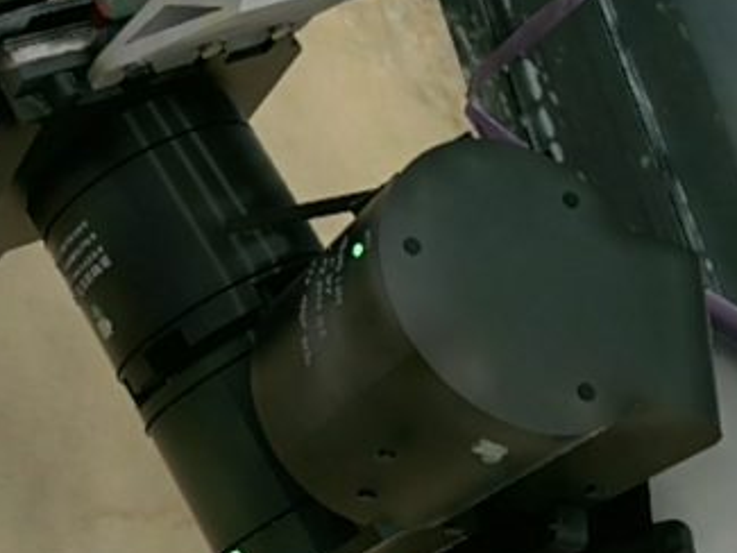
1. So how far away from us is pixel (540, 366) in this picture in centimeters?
Roughly 25.1 centimetres.
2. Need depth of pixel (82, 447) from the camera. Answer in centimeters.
Roughly 45.4 centimetres.
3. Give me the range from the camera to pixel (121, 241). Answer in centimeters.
Roughly 31.4 centimetres.
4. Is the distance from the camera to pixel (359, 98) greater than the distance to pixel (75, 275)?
Yes.
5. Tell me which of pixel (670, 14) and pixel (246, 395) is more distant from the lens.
Pixel (670, 14).
